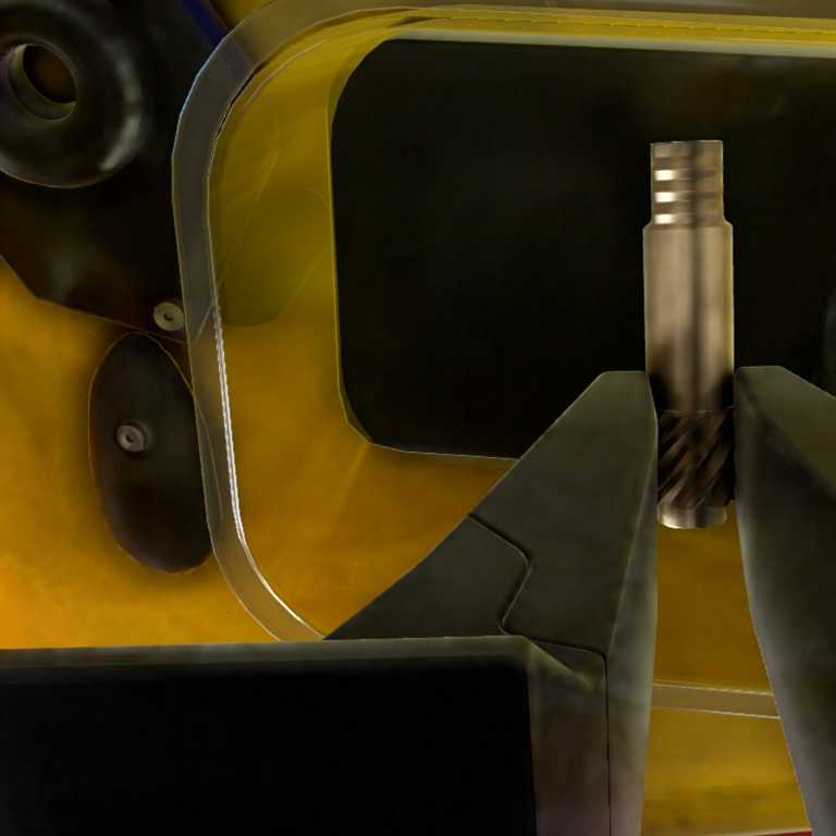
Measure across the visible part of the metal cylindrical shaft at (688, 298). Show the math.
True size ~ 3.3 cm
Edge pixels: (686, 141), (692, 528)
Size in the image = sqrt((692 - 686)**2 + (528 - 141)**2) = 387 px
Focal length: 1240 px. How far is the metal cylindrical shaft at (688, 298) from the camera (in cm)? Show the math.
Distance from the camera = focal length * true size / size in the image = 1240 * 3.3 / 387 = 10.6 cm
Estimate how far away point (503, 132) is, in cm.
15.4
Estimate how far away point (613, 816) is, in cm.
6.7
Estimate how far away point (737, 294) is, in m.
0.163
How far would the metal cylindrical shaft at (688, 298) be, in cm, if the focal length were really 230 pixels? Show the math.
Distance from the camera = focal length * true size / size in the image = 230 * 3.3 / 387 = 2.0 cm
